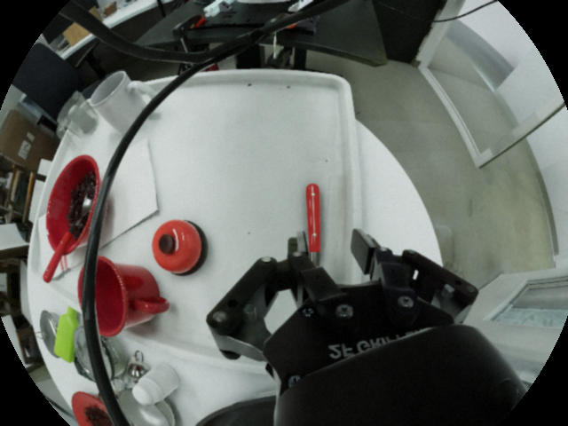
Seen from the camera, of the red handled knife at (311, 216) and the point at (381, 103) the further one is the point at (381, 103).
The depth of the point at (344, 216) is 25.2 centimetres.
The camera sees the point at (187, 82) at a depth of 31.0 centimetres.
From the lens, the white mug at (116, 100) is about 22.0 centimetres away.
The camera is separated from the white shaker at (153, 389) by 14.7 centimetres.
The camera sees the red kitchen timer at (173, 245) at a depth of 20.1 centimetres.
